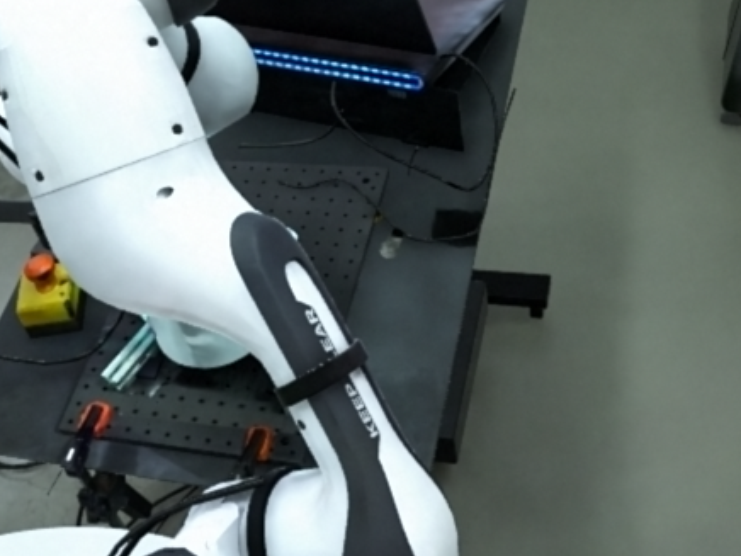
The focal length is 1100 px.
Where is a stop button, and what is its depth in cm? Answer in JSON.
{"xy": [53, 315], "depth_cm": 138.7}
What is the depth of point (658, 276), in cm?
224.0
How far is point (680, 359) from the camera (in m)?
2.11
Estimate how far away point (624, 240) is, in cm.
231.4
